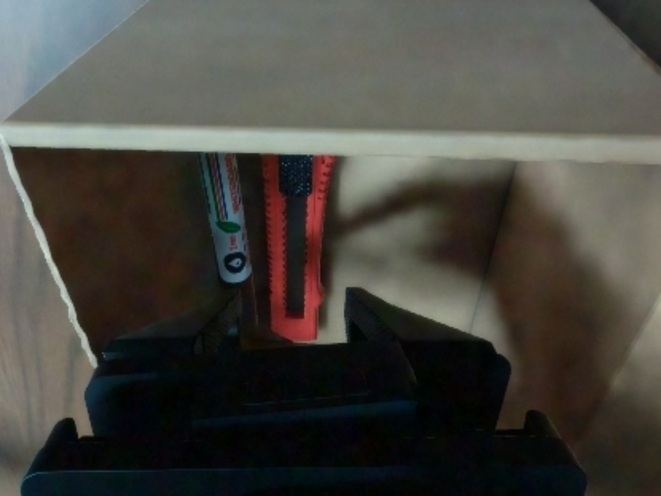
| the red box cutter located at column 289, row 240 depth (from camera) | 232 millimeters |
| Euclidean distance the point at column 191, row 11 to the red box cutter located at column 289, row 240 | 109 millimeters |
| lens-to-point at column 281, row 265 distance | 235 millimeters |
